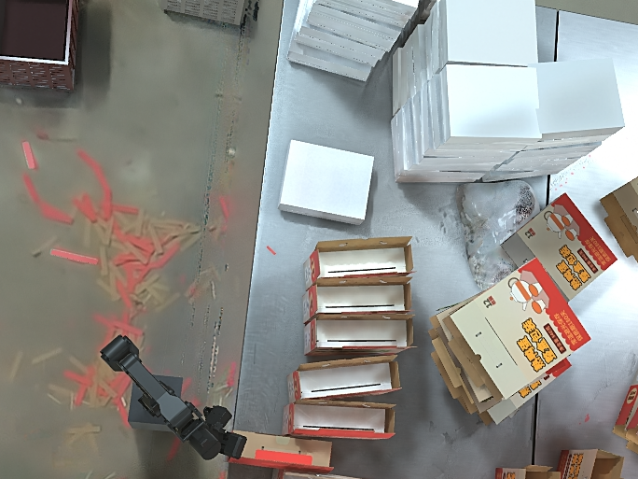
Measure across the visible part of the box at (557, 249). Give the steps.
Real size: about 27.7 cm
Opposite edges: (532, 218), (587, 284)
Size in the image = sqrt((587 - 532)^2 + (284 - 218)^2) = 86 px
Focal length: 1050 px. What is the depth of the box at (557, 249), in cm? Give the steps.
Distance from the camera = focal length * real size / size in the image = 1050 * 27.7 / 86 = 338.2 cm
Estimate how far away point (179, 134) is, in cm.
400.9
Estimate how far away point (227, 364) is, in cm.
388.4
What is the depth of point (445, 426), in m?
3.243
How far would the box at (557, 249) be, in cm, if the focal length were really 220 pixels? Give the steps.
Distance from the camera = focal length * real size / size in the image = 220 * 27.7 / 86 = 70.9 cm
